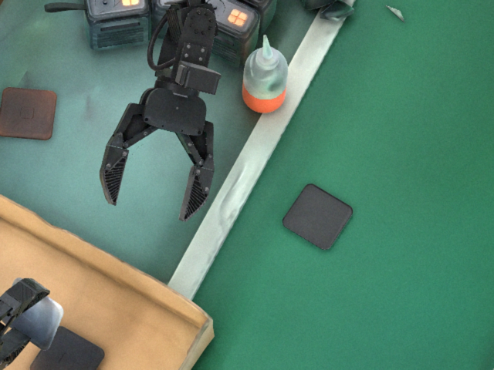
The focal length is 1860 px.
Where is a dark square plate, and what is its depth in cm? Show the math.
Pixel: (318, 207)
Opposite edges: (294, 201), (340, 231)
Apparent size = √((340 - 294)² + (231 - 201)²) = 55 px
Actual size ≈ 7.4 cm
Distance = focal length × actual size / apparent size = 1860 × 7.4 / 55 = 250.3 cm
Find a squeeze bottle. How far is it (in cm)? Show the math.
Pixel: (263, 86)
Opposite edges: (243, 78), (287, 83)
Apparent size = √((287 - 243)² + (83 - 78)²) = 44 px
Actual size ≈ 5.9 cm
Distance = focal length × actual size / apparent size = 1860 × 5.9 / 44 = 249.4 cm
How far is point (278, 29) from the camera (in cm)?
260.5
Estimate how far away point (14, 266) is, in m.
2.438
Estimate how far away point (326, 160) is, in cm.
253.8
